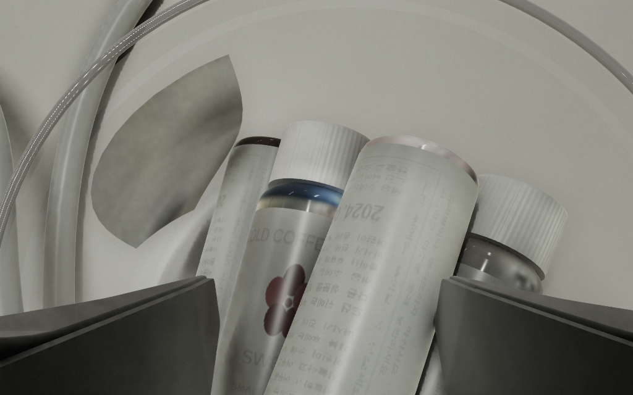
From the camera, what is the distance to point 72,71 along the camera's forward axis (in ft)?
0.649

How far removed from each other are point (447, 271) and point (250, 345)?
0.039 m

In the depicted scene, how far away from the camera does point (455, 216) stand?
122 mm

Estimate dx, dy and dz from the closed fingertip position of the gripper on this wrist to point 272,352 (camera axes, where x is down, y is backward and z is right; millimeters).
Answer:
(12, -12, -10)

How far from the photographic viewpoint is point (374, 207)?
0.392 ft

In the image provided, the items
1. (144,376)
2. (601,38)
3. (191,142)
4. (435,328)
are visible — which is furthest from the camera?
(601,38)

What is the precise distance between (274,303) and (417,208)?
33mm

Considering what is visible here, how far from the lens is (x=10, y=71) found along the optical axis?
197 mm

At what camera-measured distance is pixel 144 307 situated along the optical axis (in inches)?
2.80

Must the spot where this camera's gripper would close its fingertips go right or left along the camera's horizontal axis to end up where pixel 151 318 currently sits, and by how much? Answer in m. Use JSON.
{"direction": "left", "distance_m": 0.019}

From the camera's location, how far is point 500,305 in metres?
0.079

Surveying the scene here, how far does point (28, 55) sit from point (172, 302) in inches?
5.67

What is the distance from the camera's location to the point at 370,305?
11.2cm

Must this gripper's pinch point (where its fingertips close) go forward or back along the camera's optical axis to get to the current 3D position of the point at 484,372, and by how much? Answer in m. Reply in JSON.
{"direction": "back", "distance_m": 0.029}

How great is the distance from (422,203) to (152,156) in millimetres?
57

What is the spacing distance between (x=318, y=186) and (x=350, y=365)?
0.043 m

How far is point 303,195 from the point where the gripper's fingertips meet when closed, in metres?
0.028

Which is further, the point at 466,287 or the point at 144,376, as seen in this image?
the point at 466,287

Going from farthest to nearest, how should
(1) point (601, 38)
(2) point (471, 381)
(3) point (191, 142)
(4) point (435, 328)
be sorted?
(1) point (601, 38) → (3) point (191, 142) → (4) point (435, 328) → (2) point (471, 381)

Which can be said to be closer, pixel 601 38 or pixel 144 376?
pixel 144 376

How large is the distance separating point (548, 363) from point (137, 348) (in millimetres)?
39

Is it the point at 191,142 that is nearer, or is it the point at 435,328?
the point at 435,328

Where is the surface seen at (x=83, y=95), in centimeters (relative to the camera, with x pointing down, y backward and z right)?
(-2.7, -18.7, -6.2)

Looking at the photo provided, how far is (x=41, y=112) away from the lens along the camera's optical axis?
0.194m

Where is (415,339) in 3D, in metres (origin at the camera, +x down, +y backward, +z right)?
(0.023, -0.114, 0.016)

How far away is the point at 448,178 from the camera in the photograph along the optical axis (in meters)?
0.122

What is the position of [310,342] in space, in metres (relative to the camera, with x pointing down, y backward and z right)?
(0.023, -0.112, -0.001)
